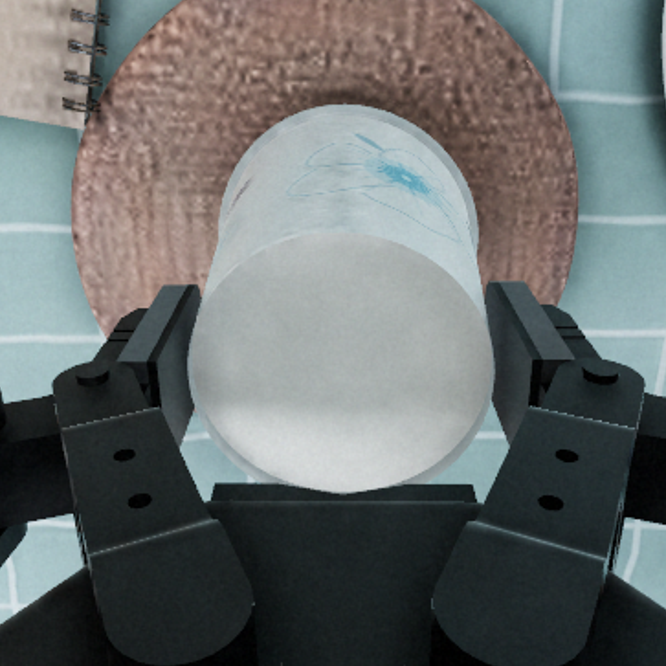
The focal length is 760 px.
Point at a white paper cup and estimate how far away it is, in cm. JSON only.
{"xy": [345, 314], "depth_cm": 13.7}
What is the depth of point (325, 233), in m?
0.132
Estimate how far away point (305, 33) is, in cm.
21.5
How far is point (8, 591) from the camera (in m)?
0.298
